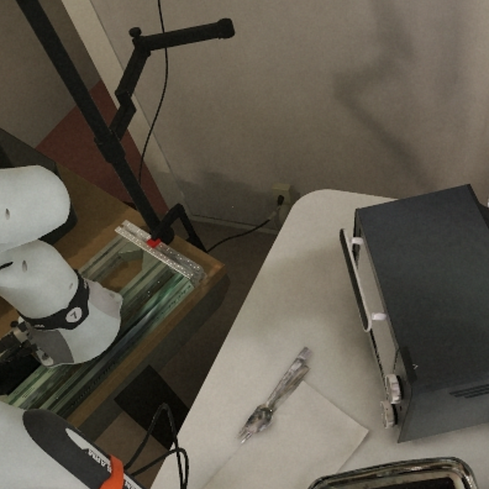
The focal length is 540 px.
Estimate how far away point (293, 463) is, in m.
0.893
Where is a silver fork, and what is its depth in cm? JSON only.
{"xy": [289, 372], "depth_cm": 98.9}
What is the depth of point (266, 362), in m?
1.019
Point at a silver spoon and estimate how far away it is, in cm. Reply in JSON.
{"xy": [256, 420], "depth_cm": 94.1}
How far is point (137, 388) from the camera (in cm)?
115.2
